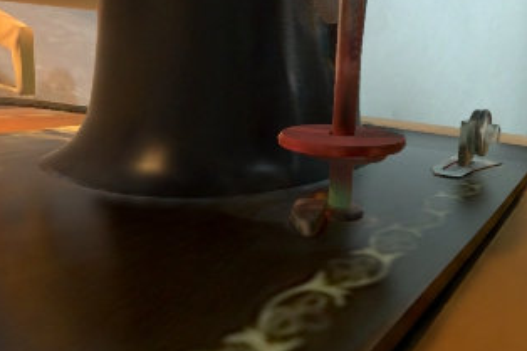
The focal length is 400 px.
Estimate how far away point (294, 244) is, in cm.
6.9
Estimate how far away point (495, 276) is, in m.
0.068
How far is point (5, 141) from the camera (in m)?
0.147
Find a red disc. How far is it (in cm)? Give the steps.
Pixel: (294, 140)
Endpoints: (278, 138), (405, 144)
Apparent span = √((405 − 278)² + (144 − 138)²) = 127 px
Real span ≈ 2.4 cm
Depth = focal length × real span / apparent span = 400 × 2.4 / 127 = 7.6 cm
